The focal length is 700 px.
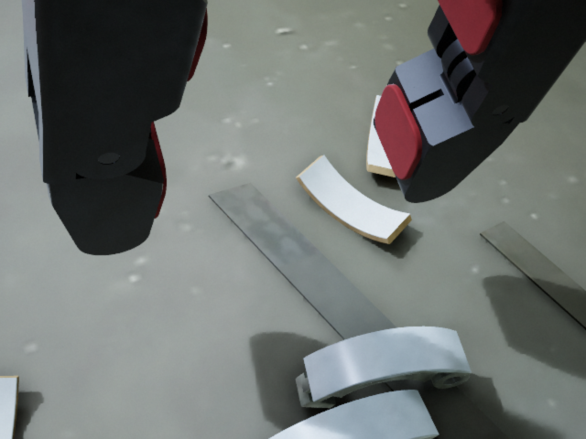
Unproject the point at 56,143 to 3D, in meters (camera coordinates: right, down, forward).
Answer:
(-0.063, -0.020, 0.186)

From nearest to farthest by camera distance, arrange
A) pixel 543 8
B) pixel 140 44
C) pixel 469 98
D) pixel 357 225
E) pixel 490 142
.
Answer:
pixel 140 44
pixel 543 8
pixel 469 98
pixel 490 142
pixel 357 225

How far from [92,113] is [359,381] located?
16.5cm

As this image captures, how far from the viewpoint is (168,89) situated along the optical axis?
0.180 meters

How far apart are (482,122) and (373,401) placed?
11.8cm

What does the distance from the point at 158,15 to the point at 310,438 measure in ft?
0.589

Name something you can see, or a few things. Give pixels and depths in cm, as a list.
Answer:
- curved metal shoe (414, 363): 29.3 cm
- thin flat bar (529, 259): 38.5 cm
- long flat metal strip (325, 283): 35.5 cm

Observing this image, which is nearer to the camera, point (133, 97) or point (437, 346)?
point (133, 97)

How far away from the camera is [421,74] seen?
26.7 centimetres

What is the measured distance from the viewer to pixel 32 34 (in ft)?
0.547

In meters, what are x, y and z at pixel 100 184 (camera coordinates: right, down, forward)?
(-0.058, -0.011, 0.212)

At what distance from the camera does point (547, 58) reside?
0.223 m

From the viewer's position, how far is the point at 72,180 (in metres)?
0.203

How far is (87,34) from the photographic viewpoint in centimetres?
15.5

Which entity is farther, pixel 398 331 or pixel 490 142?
pixel 398 331

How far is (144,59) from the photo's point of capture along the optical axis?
16.8cm

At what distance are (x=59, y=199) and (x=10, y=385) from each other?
0.383 feet

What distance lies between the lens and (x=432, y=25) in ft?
0.840
